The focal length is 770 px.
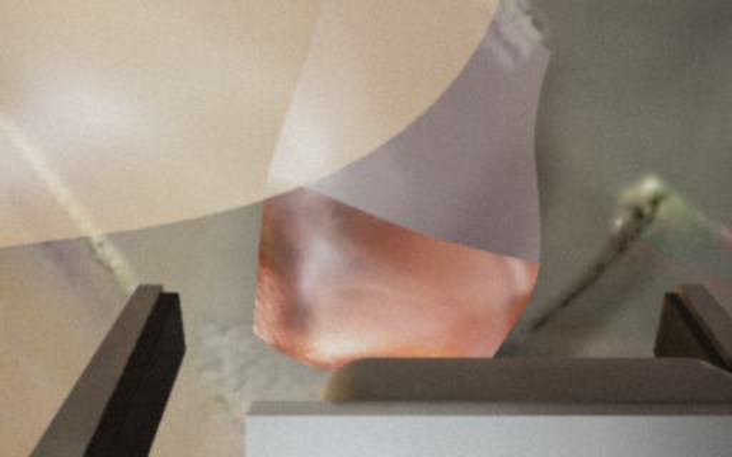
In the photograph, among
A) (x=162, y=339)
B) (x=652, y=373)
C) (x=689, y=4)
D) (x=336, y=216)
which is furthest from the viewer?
(x=689, y=4)

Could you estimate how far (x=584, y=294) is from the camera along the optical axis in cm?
22.4

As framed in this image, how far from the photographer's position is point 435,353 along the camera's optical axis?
194mm

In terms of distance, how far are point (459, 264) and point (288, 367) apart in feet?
0.217

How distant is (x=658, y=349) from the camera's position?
132 mm

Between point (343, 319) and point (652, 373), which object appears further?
point (343, 319)

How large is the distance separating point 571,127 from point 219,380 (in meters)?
0.126

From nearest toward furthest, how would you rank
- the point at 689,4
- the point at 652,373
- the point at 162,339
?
the point at 652,373, the point at 162,339, the point at 689,4

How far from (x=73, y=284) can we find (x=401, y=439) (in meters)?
0.216

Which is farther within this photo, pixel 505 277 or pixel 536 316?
pixel 536 316

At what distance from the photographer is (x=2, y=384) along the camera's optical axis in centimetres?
22.6

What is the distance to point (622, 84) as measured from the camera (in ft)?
0.726

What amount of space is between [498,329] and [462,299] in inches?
0.57

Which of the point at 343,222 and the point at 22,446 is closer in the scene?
the point at 343,222

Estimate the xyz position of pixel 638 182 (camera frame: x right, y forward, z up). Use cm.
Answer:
(7.9, 22.2, 1.3)

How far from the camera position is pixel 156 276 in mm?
224

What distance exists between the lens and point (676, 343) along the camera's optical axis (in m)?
0.124

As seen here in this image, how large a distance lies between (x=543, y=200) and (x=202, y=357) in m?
0.110

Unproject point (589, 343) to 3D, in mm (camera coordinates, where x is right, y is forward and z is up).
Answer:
(65, 224, -34)

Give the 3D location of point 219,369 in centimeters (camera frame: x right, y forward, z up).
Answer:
(-4.3, 22.5, -4.1)

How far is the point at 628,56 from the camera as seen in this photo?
8.70 inches

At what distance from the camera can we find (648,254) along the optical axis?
223mm

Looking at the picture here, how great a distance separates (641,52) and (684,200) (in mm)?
45
